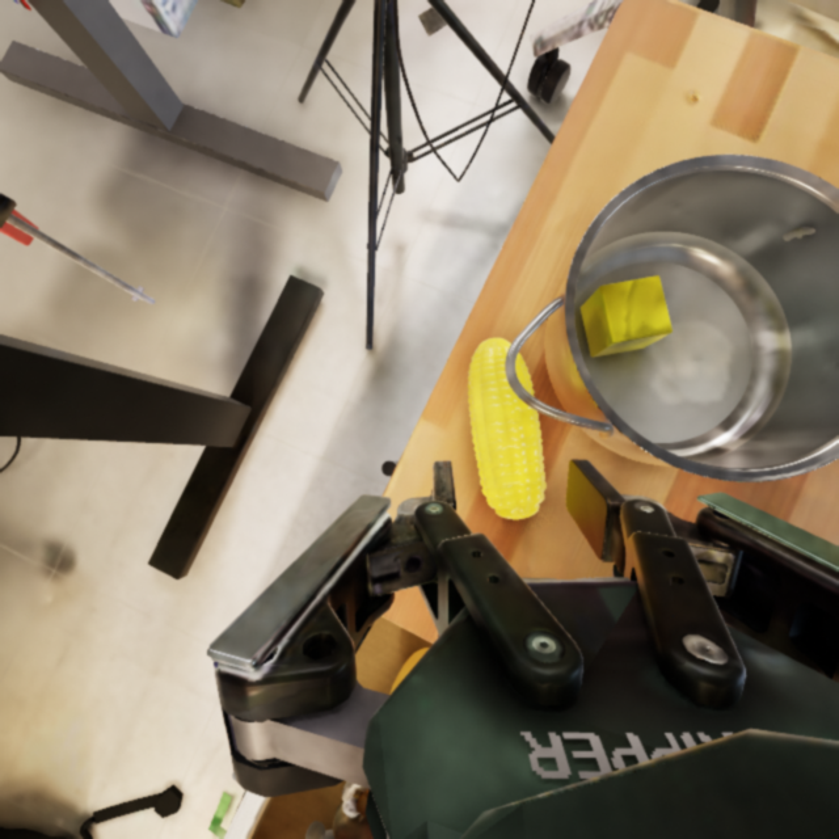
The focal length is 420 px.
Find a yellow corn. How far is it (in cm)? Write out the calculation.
Position in the image: (510, 450)
Endpoints: (493, 338), (519, 519)
Apparent size = √((519 − 493)² + (519 − 338)²) = 183 px
Actual size ≈ 8.9 cm
Depth = focal length × actual size ÷ apparent size = 420 × 8.9 ÷ 183 = 20.4 cm
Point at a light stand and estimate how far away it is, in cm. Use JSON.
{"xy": [388, 28], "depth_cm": 50.6}
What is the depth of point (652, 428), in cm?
22.4
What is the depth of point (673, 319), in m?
0.229
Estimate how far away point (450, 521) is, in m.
0.114
